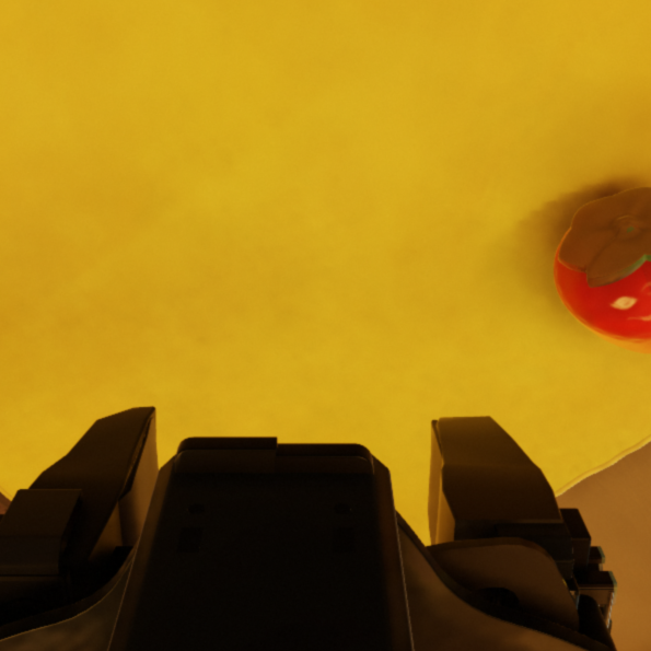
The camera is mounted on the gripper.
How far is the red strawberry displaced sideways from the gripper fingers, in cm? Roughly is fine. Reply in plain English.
Should be 8 cm to the right.
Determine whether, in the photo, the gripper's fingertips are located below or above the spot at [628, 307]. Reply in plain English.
The gripper's fingertips appear below the spot at [628, 307] in the photo.
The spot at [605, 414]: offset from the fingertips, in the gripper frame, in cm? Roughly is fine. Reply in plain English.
In the end effector's own frame, reaching the spot at [605, 414] takes a move of 9 cm to the right, 5 cm down and 9 cm forward.
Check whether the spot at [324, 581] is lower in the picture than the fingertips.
Yes.
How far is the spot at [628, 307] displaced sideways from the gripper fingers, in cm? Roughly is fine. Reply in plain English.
Should be 8 cm to the right.
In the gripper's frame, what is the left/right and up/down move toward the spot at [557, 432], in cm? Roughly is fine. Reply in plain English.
Shift 8 cm to the right and 5 cm down.
